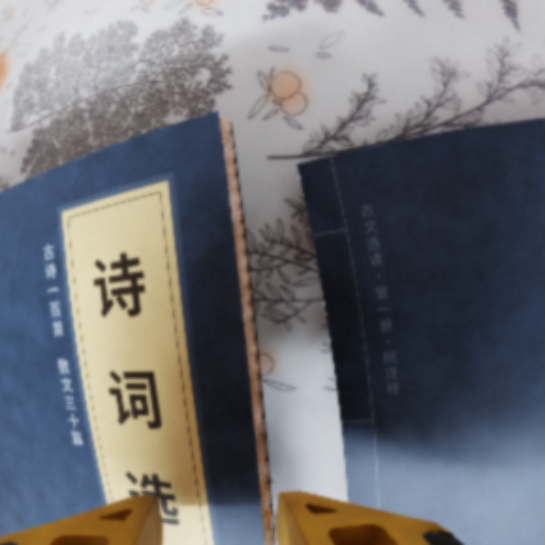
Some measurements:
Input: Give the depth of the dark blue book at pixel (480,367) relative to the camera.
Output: Estimated at 0.090 m.
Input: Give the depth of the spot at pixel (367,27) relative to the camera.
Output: Estimated at 0.117 m.
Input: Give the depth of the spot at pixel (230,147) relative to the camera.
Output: Estimated at 0.086 m.
